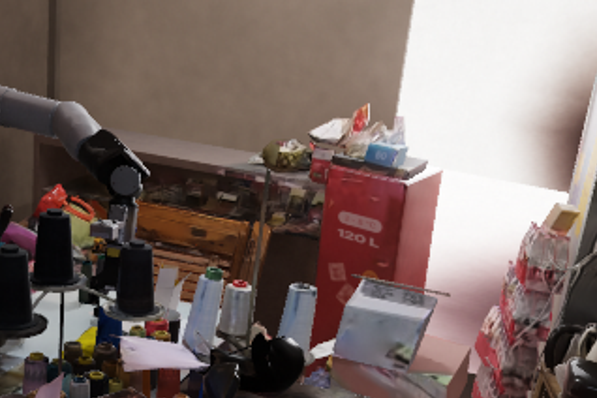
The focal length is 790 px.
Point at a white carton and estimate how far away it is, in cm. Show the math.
Position in the image: (376, 338)
Edges: (343, 313), (424, 332)
Size in the image = √((424 − 343)² + (332 − 313)²) = 83 px
Real size ≈ 19.0 cm
Distance from the camera = focal length × real size ÷ size in the image = 790 × 19.0 ÷ 83 = 180.8 cm
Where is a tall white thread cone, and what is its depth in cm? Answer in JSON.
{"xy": [306, 295], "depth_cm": 163.2}
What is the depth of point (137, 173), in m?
1.572
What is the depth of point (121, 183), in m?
1.569
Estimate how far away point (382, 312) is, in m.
1.804
